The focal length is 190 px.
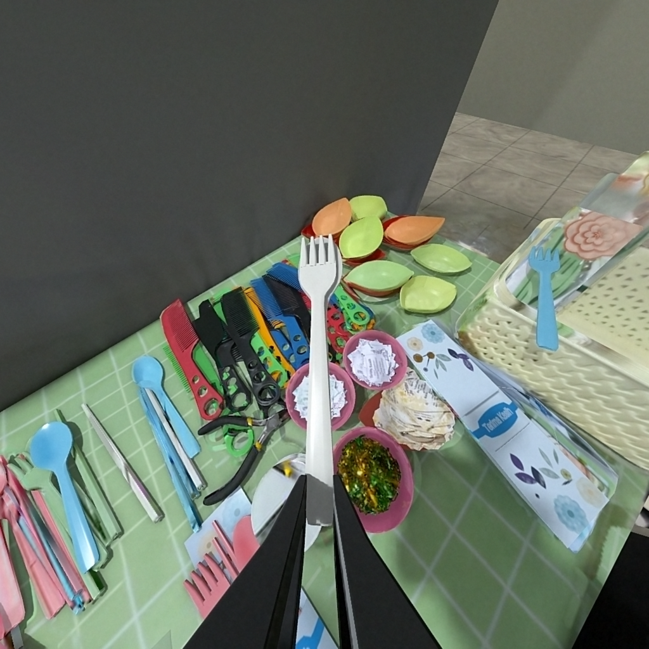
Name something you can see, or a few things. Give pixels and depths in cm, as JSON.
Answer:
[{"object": "red comb", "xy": [180, 328], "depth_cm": 30.1}, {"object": "blue spoon", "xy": [56, 440], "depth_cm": 22.6}, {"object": "blue comb", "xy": [288, 320], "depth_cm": 30.6}, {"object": "green comb", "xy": [198, 357], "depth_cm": 28.3}]

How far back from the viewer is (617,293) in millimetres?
259

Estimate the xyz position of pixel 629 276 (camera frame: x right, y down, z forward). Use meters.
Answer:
(0.385, -0.060, 0.243)

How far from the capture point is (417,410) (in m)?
0.210

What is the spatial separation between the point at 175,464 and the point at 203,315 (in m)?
0.198

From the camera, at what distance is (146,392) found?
257mm

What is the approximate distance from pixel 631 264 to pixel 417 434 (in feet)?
1.111

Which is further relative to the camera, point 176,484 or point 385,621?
point 176,484

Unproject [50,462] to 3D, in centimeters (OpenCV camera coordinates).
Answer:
(-30.3, 15.2, 21.3)

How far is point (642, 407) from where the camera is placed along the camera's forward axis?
0.546 feet

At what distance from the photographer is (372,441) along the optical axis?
0.197 metres

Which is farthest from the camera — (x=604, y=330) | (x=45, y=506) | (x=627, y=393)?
(x=604, y=330)

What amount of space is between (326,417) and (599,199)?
0.381 meters

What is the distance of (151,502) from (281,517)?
0.251 meters

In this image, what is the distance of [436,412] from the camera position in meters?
0.209

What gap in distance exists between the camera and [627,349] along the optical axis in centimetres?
27.5

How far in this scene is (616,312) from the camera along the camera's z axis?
269 mm

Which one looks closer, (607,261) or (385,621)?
(385,621)
